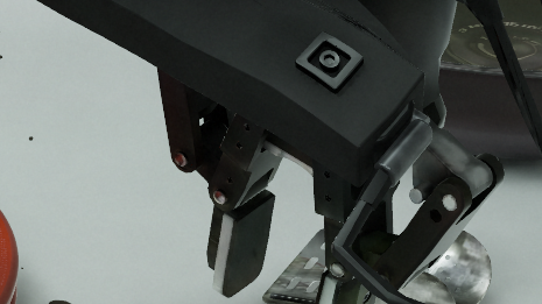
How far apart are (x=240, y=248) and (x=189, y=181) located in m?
0.20

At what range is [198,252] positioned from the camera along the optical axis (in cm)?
117.3

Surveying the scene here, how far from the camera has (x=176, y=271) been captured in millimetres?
1157

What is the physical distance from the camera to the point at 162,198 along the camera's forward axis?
3.987 feet

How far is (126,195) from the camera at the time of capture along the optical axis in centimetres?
121.7

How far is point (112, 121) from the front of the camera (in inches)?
50.44

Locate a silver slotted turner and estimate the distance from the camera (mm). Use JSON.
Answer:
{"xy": [272, 296], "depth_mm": 1134}

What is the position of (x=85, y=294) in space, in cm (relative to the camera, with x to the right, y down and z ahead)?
(-7.1, 5.5, 113.7)

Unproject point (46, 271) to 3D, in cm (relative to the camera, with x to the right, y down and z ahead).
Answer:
(-8.7, 4.7, 115.2)

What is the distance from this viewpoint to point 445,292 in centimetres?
110.3

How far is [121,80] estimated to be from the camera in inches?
52.01

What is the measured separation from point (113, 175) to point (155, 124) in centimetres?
5.5

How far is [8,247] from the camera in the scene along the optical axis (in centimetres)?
109.4
